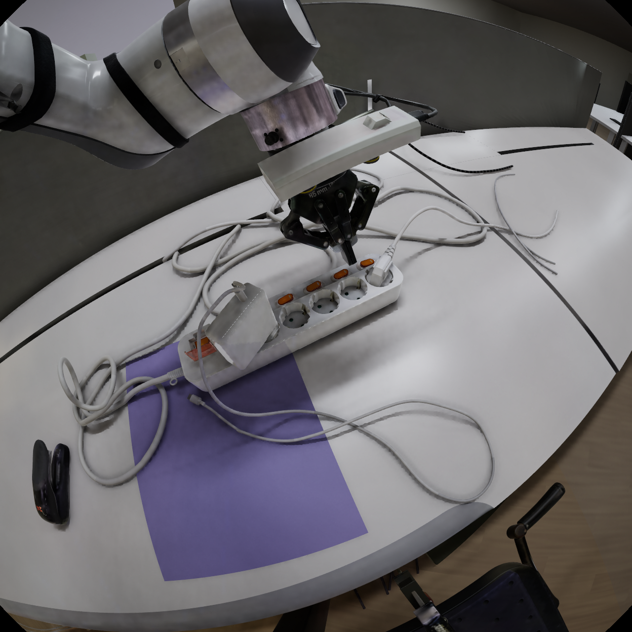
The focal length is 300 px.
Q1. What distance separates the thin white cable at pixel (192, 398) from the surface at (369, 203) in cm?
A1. About 32.9 cm

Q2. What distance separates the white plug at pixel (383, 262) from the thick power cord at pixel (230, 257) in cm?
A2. About 26.5 cm

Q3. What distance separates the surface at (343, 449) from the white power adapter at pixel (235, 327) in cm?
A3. About 18.1 cm

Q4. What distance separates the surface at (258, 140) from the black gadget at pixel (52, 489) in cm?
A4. About 52.7 cm

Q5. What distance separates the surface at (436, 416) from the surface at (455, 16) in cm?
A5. About 95.0 cm

